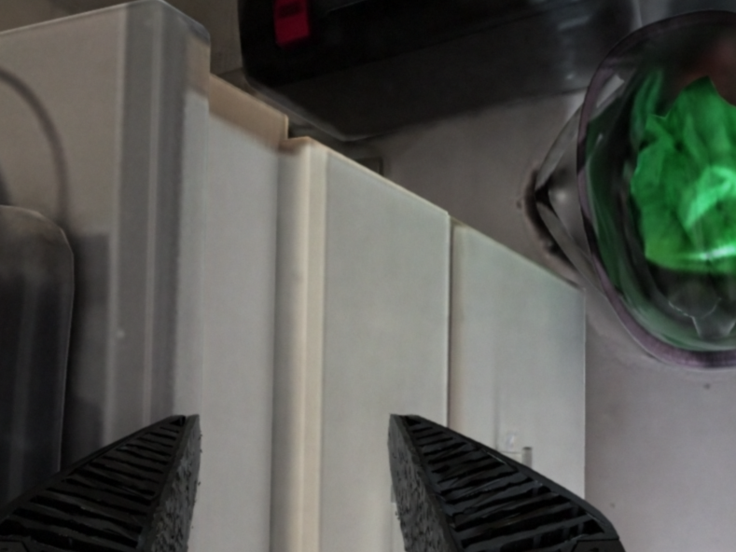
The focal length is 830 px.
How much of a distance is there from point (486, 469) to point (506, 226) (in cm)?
88.8

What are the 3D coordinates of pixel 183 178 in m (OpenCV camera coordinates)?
(-0.047, -0.025, 0.209)

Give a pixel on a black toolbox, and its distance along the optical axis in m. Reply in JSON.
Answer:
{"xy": [507, 18], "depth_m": 0.788}

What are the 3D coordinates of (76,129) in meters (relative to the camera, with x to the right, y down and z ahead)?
(-0.075, -0.038, 0.209)

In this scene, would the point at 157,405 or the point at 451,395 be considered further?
the point at 451,395

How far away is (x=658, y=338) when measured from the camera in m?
0.730

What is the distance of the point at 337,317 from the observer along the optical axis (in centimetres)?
30.0

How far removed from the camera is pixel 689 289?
0.749 meters

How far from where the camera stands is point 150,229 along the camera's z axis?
0.198 metres

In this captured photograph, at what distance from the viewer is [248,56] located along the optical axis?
889 mm

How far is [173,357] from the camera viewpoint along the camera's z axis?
203mm

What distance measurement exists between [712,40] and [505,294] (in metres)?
0.378

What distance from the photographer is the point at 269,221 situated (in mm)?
280

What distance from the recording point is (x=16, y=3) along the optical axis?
2.829ft

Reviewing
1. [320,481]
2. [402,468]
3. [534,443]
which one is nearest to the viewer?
[402,468]

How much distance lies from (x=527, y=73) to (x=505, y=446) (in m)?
0.514

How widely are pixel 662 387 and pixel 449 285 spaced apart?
586mm

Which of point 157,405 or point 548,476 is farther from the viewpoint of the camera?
point 548,476
